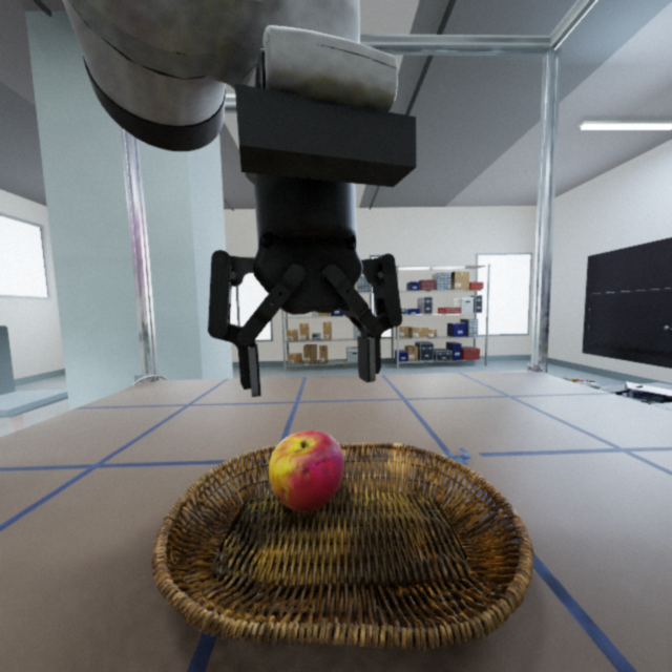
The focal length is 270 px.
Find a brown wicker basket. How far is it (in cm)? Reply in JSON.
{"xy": [184, 593], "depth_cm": 15.4}
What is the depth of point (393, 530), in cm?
23.6
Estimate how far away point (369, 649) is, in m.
0.161
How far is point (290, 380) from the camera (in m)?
0.800
